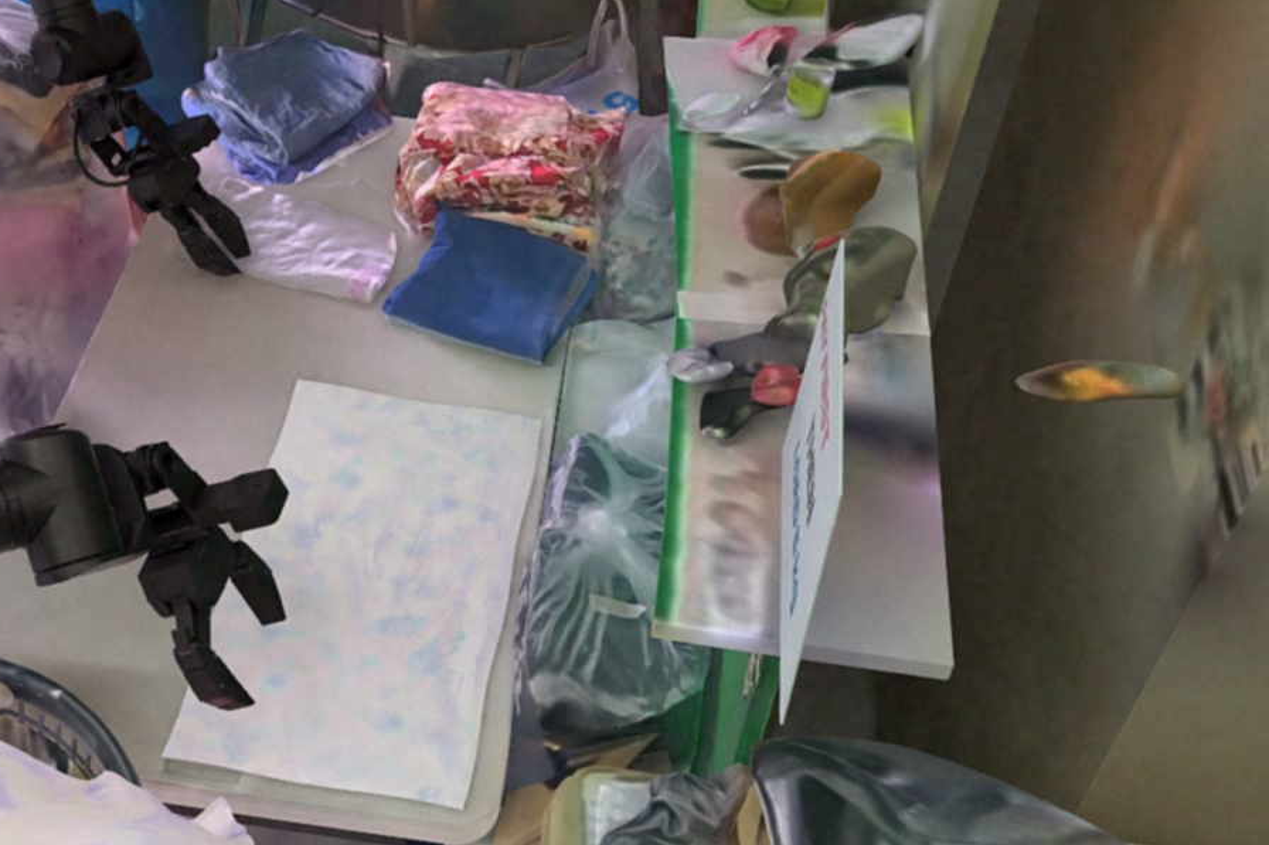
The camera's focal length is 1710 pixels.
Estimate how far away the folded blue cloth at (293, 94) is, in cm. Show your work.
True size ≈ 23.3 cm
Edges: (225, 46), (353, 138)
Size in the image = √((353 - 225)² + (138 - 46)²) = 158 px
Distance = focal length × true size / size in the image = 1710 × 23.3 / 158 = 252.2 cm
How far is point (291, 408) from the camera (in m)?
2.116
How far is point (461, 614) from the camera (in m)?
1.906
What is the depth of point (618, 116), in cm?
248.1
